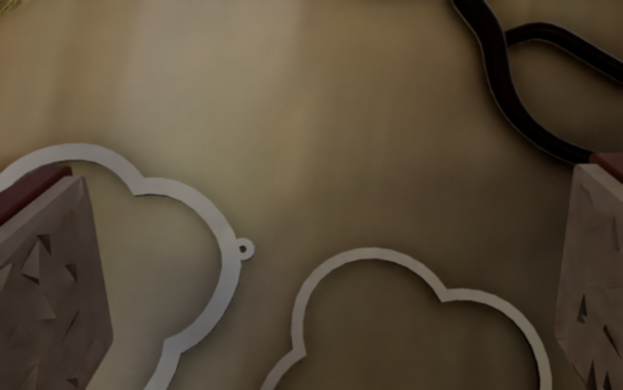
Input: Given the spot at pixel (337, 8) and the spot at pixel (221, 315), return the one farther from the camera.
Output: spot at pixel (337, 8)
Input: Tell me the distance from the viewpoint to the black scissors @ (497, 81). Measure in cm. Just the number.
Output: 18.5
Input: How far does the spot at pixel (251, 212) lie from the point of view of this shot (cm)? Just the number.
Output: 18.2
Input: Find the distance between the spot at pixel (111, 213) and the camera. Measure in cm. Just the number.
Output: 18.1
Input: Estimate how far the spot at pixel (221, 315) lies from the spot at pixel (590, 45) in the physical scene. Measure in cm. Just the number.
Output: 13.8
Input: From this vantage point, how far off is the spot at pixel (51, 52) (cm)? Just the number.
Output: 19.4
